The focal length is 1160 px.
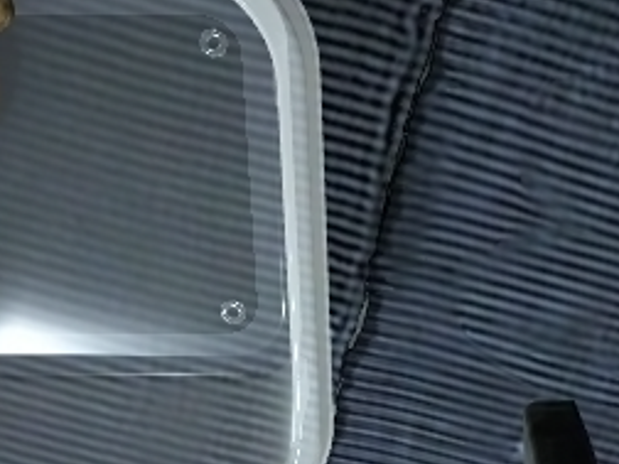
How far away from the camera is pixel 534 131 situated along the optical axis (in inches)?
8.81

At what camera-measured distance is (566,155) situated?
22.5 centimetres

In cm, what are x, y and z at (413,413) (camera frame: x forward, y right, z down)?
(24.6, 2.2, 3.9)

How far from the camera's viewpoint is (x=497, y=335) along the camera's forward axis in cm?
23.8

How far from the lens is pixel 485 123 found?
224 millimetres

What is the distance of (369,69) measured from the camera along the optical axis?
8.79 inches

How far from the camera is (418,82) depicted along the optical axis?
223 millimetres

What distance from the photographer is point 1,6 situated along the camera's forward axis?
0.218 metres

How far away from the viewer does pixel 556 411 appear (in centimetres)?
15.7

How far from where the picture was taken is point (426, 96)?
0.222 m
